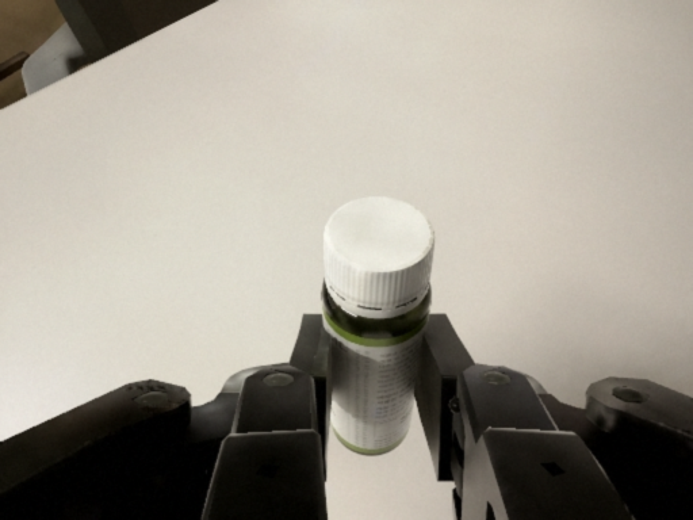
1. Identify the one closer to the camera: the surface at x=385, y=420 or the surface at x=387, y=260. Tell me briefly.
The surface at x=387, y=260 is nearer.
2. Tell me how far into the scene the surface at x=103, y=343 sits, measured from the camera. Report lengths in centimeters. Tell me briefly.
25.0cm from the camera.
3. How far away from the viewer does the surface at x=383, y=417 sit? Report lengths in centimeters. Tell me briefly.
The camera is 13.1cm from the surface at x=383, y=417.
